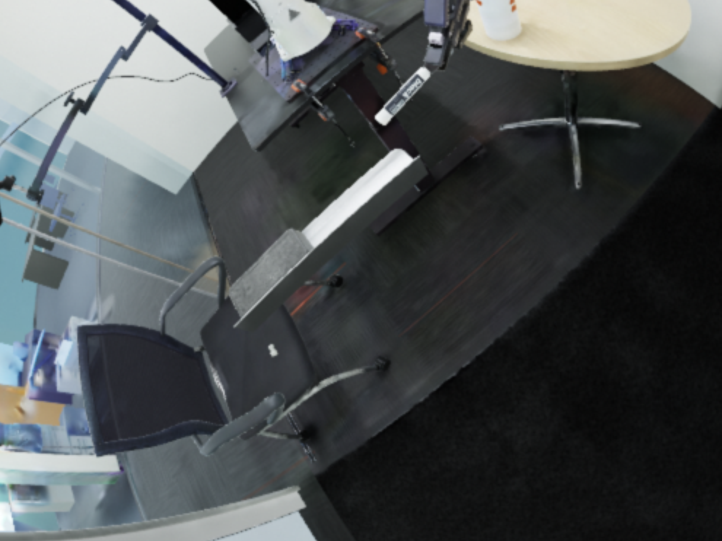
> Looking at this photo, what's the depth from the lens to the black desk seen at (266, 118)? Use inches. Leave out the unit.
33.4
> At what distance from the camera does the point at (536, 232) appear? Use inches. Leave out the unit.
46.3
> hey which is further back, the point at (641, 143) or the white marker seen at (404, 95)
point at (641, 143)
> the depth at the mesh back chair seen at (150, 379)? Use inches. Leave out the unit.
38.2
